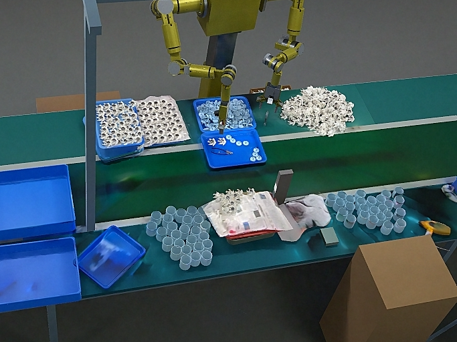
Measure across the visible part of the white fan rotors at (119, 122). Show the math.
True size ≈ 21.5 cm
Edge pixels: (99, 125), (138, 121)
Size in the image = √((138 − 99)² + (125 − 121)²) = 39 px
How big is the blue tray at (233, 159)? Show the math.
True size ≈ 33.7 cm
Edge pixels: (204, 151), (261, 144)
Size in the image = √((261 − 204)² + (151 − 144)²) = 57 px
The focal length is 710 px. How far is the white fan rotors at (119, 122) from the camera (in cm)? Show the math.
Depth = focal length × true size / size in the image = 710 × 21.5 / 39 = 391.4 cm
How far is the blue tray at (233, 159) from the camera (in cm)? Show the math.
Depth = focal length × true size / size in the image = 710 × 33.7 / 57 = 419.8 cm
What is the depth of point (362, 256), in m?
3.504
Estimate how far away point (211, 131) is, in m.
4.022
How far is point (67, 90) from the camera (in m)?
5.171
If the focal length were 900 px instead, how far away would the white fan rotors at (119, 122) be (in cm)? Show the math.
Depth = focal length × true size / size in the image = 900 × 21.5 / 39 = 496.2 cm
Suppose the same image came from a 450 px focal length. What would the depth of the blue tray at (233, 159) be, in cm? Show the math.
Depth = focal length × true size / size in the image = 450 × 33.7 / 57 = 266.1 cm
